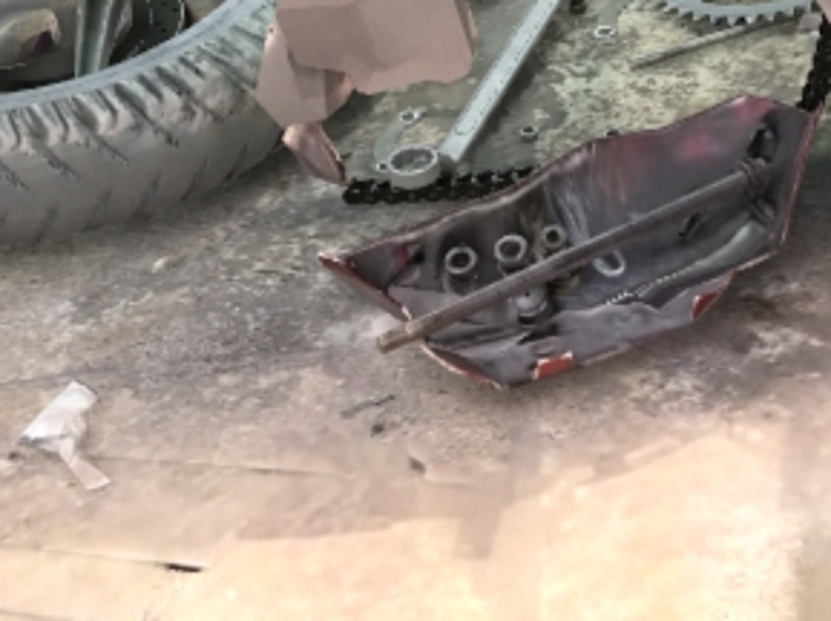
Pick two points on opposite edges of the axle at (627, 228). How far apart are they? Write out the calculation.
Real span ≈ 31.5 cm
Opposite edges: (382, 333), (768, 169)
Apparent span = √((768 − 382)² + (333 − 169)²) = 419 px
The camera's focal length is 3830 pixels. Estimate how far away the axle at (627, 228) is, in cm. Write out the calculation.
Depth = focal length × real span / apparent span = 3830 × 31.5 / 419 = 287.9 cm
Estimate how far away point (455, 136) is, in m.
3.012
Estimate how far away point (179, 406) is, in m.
2.818
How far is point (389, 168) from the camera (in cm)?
294.6
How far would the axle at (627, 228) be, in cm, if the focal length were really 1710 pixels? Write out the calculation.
Depth = focal length × real span / apparent span = 1710 × 31.5 / 419 = 128.6 cm
